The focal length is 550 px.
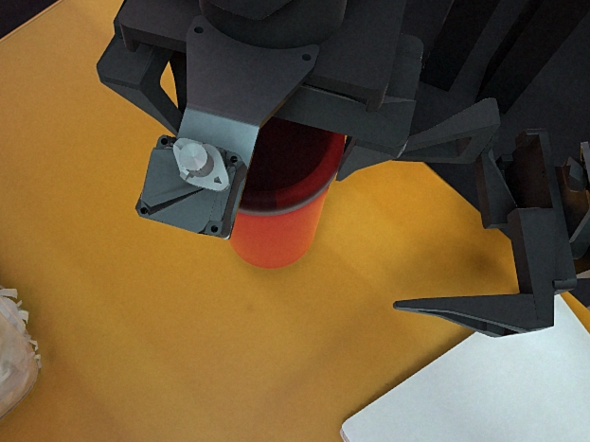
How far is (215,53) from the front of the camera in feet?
0.635

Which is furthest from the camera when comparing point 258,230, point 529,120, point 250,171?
point 529,120

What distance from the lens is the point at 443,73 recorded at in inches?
31.99

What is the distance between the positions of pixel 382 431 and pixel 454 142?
217 mm

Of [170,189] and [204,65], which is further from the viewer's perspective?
[204,65]

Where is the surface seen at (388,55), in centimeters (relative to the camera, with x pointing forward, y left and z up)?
(20.5, -3.5, 6.2)

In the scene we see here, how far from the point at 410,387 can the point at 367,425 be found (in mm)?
42

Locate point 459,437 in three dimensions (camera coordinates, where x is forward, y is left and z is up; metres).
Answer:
(0.403, -0.120, -0.157)

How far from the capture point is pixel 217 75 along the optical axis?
0.189 meters

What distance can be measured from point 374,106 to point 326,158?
76 millimetres

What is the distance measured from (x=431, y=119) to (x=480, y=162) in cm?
46.7

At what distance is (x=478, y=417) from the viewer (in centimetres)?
40.5

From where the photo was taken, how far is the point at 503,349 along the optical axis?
1.372 feet

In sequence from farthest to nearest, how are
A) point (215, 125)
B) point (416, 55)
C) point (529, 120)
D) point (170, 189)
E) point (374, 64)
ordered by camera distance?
point (529, 120), point (416, 55), point (374, 64), point (215, 125), point (170, 189)

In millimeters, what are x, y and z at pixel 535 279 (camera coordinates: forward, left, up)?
(314, -138, -34)

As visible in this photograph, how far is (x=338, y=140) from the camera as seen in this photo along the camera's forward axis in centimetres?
28.1

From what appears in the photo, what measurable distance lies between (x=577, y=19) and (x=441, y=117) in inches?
9.69

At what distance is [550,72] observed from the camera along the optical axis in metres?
0.867

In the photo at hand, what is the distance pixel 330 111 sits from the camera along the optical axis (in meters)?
0.214

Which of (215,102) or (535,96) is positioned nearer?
(215,102)

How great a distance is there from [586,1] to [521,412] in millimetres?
460

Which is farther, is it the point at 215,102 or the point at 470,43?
the point at 470,43

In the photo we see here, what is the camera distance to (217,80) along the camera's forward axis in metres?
0.188
